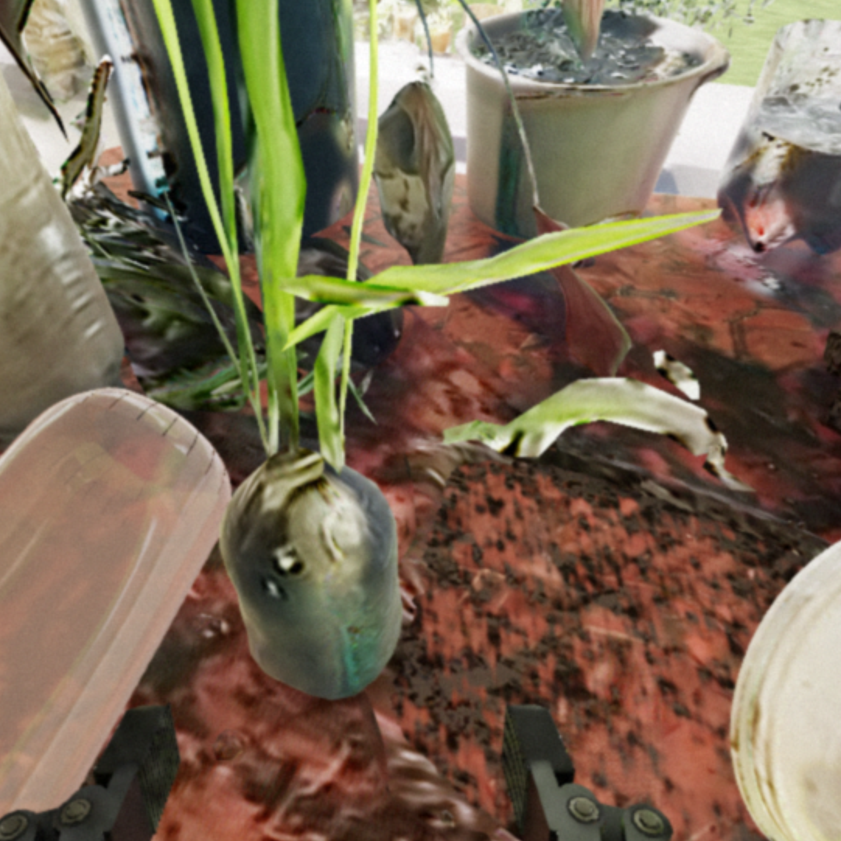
Q1. On which side, left or right, of the fingers is the beige pot @ 597,128? Answer in a sentence.
A1. For the beige pot @ 597,128, it's right.

Q2. How far must I push the gripper forward so the fingertips line up with the seedling @ 302,586? Give it in cm. Tell me briefly.
A2. About 4.5 centimetres along the axis.

Q3. Estimate the straight-line distance from the gripper tips to the cut plastic bottle planter @ 816,103. Give it in cm. Tell me briefly.
A3. About 44.5 centimetres from the cut plastic bottle planter @ 816,103.

Q4. how far should the hand go to the side and up or down to be in front of point 829,572
Give it in cm. Answer in a sentence.
A4. 12.6 centimetres to the right and 1.9 centimetres up should do it.

Q5. What move in the gripper's own frame would carry the fingertips to point 532,123? Give it in cm. Tell me briefly.
A5. 11.1 centimetres to the right, 16.3 centimetres up and 33.7 centimetres forward.

Q6. How far ahead of the fingertips is the beige pot @ 597,128, measured along the gripper's pointing direction? Give it in cm. Tell me briefly.
A6. About 32.6 centimetres.

Q7. Determine if the end effector, advanced 1.5 centimetres along its pointing direction, would still be short of point 829,572.
A7. yes

Q8. Gripper needs to go left or right to reach the seedling @ 302,586? Tell me briefly.
A8. Easy: left.

